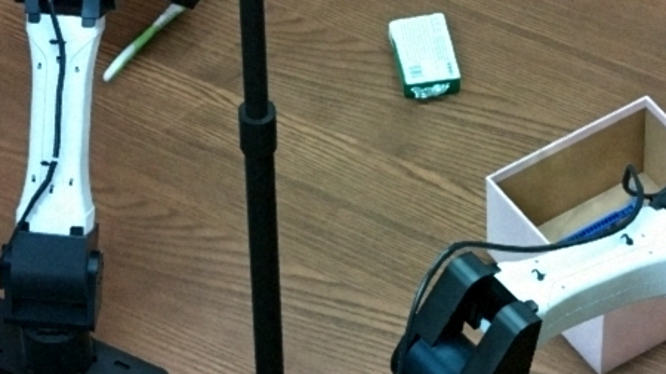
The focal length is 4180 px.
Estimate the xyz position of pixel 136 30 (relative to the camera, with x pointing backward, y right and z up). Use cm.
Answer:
(-410.9, -19.2, 15.4)

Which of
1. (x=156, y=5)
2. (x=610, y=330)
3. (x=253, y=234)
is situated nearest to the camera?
(x=253, y=234)

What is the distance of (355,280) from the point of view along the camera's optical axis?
12.746ft

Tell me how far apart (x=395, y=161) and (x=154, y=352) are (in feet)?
1.06

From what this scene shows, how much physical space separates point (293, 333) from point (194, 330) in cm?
9.1

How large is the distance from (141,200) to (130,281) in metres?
0.10

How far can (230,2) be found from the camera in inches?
162.72

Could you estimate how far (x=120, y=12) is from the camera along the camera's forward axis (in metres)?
4.13

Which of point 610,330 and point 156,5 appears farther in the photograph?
point 156,5

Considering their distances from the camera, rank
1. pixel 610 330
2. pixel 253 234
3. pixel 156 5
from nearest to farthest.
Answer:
pixel 253 234
pixel 610 330
pixel 156 5

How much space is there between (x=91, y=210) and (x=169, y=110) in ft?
1.18

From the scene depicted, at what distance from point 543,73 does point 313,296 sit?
36.0 cm

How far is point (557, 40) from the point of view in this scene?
408.8cm

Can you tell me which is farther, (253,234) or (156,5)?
(156,5)

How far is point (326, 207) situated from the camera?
394.7cm

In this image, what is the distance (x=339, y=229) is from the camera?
12.885 feet

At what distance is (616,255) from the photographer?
3322 mm

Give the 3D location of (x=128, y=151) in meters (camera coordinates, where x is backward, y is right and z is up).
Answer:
(-4.001, -0.196, 0.034)

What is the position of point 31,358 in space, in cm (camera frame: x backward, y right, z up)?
(-373.6, -26.9, -15.3)

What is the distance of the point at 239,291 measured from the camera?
387.8 cm

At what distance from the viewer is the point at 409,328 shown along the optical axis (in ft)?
10.44

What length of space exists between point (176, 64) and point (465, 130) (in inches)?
11.59
